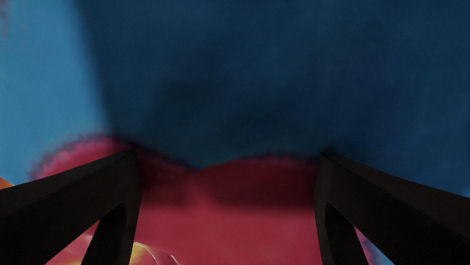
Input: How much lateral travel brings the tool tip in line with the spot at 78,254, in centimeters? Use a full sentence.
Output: Centering the tool tip on the spot at 78,254 calls for a sideways translation of 7.3 centimeters left.
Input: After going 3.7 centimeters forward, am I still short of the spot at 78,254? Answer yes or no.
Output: Yes
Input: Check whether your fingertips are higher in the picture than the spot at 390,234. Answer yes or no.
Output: Yes.
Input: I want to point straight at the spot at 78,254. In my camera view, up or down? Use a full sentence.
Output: Seen from the hand camera, aiming at the spot at 78,254 calls for a shift down.
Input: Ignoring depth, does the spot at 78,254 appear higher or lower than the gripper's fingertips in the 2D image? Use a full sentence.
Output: The spot at 78,254 is lower in the 2D image.
